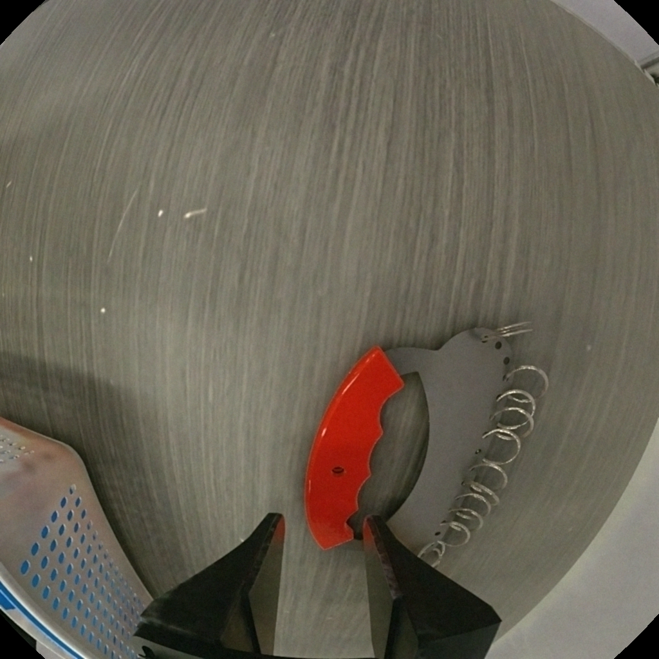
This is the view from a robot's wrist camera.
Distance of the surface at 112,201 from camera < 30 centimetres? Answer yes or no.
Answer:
yes
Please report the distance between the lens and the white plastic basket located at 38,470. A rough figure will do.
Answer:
9 centimetres
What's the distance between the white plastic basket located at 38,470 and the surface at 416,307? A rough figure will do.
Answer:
21 centimetres
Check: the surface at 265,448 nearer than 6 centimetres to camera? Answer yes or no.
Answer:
no
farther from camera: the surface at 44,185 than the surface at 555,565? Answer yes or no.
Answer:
no
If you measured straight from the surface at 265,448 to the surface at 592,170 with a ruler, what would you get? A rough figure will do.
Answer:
23 centimetres
